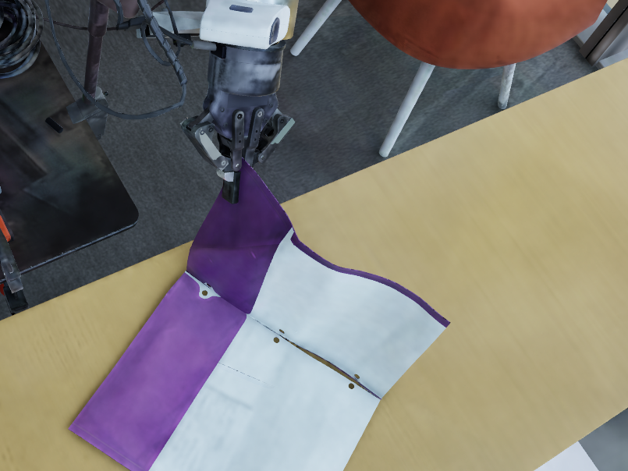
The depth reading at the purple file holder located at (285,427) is 96.4 cm.
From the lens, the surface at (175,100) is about 204.3 cm away.
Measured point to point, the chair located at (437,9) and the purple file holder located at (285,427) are 99.5 cm apart.
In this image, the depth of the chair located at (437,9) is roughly 163.2 cm.
